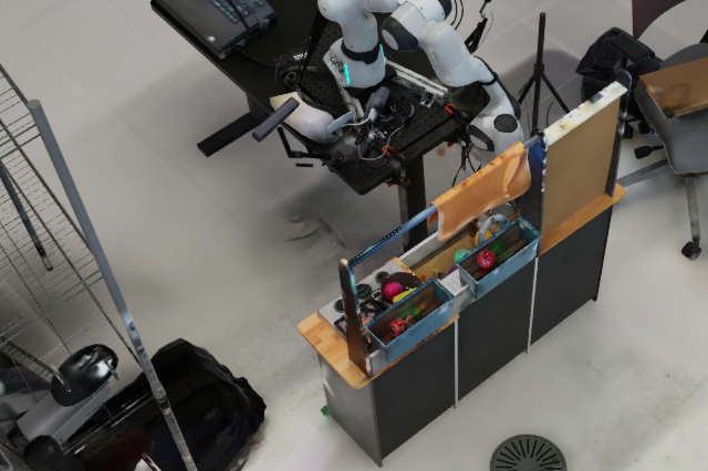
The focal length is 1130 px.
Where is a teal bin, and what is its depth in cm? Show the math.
Location: (518, 232)
Edges: (460, 285), (535, 230)
Apparent span = √((535 - 460)² + (285 - 230)²) = 93 px
True span ≈ 27.6 cm
Distance = focal length × true span / apparent span = 1130 × 27.6 / 93 = 335.4 cm
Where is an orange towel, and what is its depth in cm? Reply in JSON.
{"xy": [450, 208], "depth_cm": 302.6}
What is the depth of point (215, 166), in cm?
458.2
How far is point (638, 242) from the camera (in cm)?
424.9
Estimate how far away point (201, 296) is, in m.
4.22
